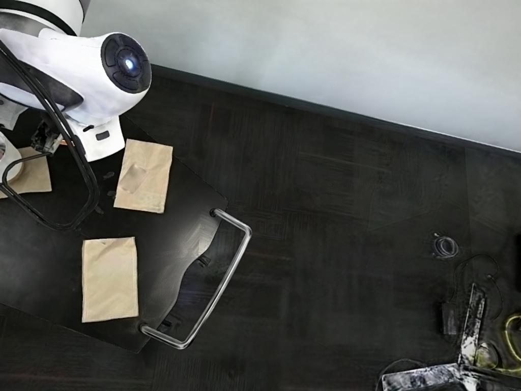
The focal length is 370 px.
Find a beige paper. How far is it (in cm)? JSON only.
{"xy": [139, 194], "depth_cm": 82.9}
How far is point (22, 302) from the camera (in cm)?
71.7
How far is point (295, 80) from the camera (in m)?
1.891
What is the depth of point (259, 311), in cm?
181.3
